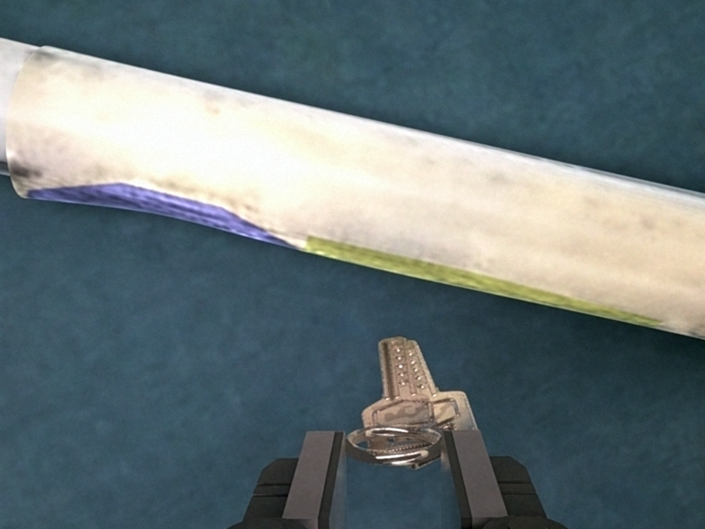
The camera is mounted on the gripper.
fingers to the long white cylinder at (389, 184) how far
About 8.2cm
